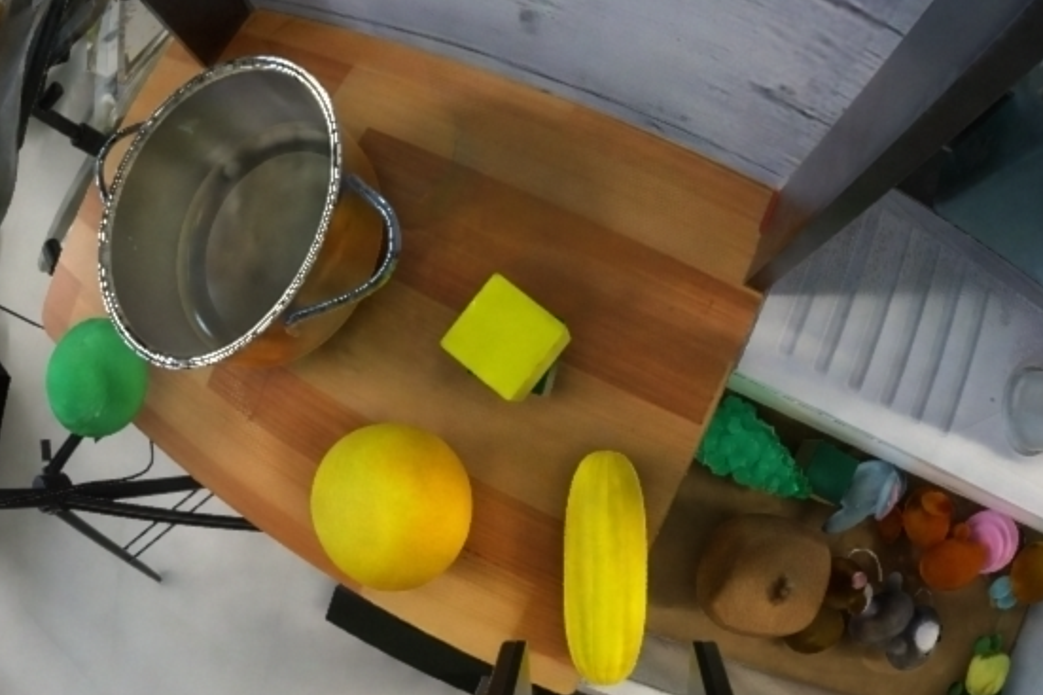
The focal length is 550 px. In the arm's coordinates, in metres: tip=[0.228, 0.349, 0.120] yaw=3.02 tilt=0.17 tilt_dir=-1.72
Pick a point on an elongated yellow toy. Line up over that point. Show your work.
Elongated yellow toy: pixel (599, 625)
Where the gripper would land: (606, 615)
Offset right in the image ≈ -0.002 m
Offset up in the image ≈ -0.004 m
Image right, in the arm's axes = (cos(yaw), sin(yaw)) = (cos(3.02), sin(3.02)) = (-0.993, 0.121)
Image up, in the arm's axes = (-sin(yaw), cos(yaw)) = (-0.121, -0.993)
Move = offset right × image right + offset up × image up = -0.002 × (-0.993, 0.121) + (-0.004) × (-0.121, -0.993) = (0.002, 0.004) m
New position = tip + move = (0.228, 0.349) + (0.002, 0.004) = (0.230, 0.353) m
Distance to move = √(0.002² + 0.004²) = 0.004 m
Lined up already (within 0.02 m)? 0.004 < 0.02, so yes
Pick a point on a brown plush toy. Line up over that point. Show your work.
Brown plush toy: pixel (792, 576)
Where the gripper would land: (606, 615)
Offset right in the image ≈ 0.094 m
Offset up in the image ≈ -0.010 m (as if seen from straight overhead; perspective puts the point's pixel above the landing spot)
Image right, in the arm's axes = (cos(yaw), sin(yaw)) = (cos(3.02), sin(3.02)) = (-0.993, 0.121)
Image up, in the arm's axes = (-sin(yaw), cos(yaw)) = (-0.121, -0.993)
Move = offset right × image right + offset up × image up = 0.094 × (-0.993, 0.121) + (-0.010) × (-0.121, -0.993) = (-0.092, 0.021) m
New position = tip + move = (0.228, 0.349) + (-0.092, 0.021) = (0.136, 0.370) m
Distance to move = √((-0.092)² + 0.021²) = 0.094 m
Lined up already (within 0.02 m)? 0.094 ≥ 0.02, so no
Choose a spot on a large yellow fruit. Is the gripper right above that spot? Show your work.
Large yellow fruit: pixel (370, 489)
Where the gripper would land: (606, 615)
Offset right in the image ≈ -0.078 m
Offset up in the image ≈ 0.049 m
Image right, in the arm's axes = (cos(yaw), sin(yaw)) = (cos(3.02), sin(3.02)) = (-0.993, 0.121)
Image up, in the arm's axes = (-sin(yaw), cos(yaw)) = (-0.121, -0.993)
Move = offset right × image right + offset up × image up = -0.078 × (-0.993, 0.121) + 0.049 × (-0.121, -0.993) = (0.072, -0.058) m
New position = tip + move = (0.228, 0.349) + (0.072, -0.058) = (0.300, 0.291) m
Distance to move = √(0.072² + (-0.058)²) = 0.092 m
Lined up (within 0.02 m)? 0.092 ≥ 0.02, so no
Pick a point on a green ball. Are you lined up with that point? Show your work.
Green ball: pixel (105, 375)
Where the gripper would land: (606, 615)
Offset right in the image ≈ -0.227 m
Offset up in the image ≈ 0.081 m
Image right, in the arm's axes = (cos(yaw), sin(yaw)) = (cos(3.02), sin(3.02)) = (-0.993, 0.121)
Image up, in the arm's axes = (-sin(yaw), cos(yaw)) = (-0.121, -0.993)
Move = offset right × image right + offset up × image up = -0.227 × (-0.993, 0.121) + 0.081 × (-0.121, -0.993) = (0.216, -0.108) m
New position = tip + move = (0.228, 0.349) + (0.216, -0.108) = (0.444, 0.241) m
Distance to move = √(0.216² + (-0.108)²) = 0.241 m
Lined up (within 0.02 m)? 0.241 ≥ 0.02, so no
